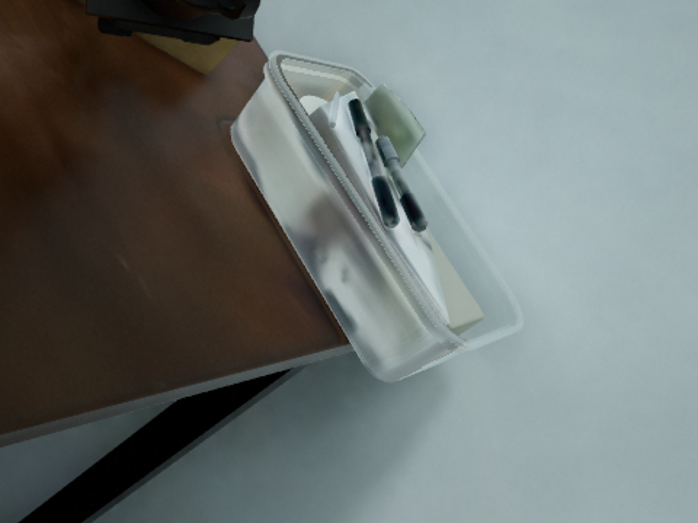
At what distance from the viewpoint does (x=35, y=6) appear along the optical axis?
24.12 inches

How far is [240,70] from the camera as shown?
0.798m

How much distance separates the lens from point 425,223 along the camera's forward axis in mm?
694

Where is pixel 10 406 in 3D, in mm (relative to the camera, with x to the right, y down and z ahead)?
(-148, 63, 407)

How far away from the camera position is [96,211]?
0.534 m

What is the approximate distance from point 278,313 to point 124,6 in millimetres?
213

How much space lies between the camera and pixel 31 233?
482 mm

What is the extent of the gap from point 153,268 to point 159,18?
0.487ft

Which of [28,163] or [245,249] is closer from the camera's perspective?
[28,163]

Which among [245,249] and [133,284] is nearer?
[133,284]

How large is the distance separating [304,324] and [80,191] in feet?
0.586

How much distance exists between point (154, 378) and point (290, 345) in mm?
133

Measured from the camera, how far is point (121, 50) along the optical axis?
2.181 ft

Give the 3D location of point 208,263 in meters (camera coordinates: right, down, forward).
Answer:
(-0.088, 0.001, 0.589)

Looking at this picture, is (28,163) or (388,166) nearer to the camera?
(28,163)

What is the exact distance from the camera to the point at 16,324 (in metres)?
0.437

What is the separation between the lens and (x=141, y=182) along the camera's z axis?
58.6 cm
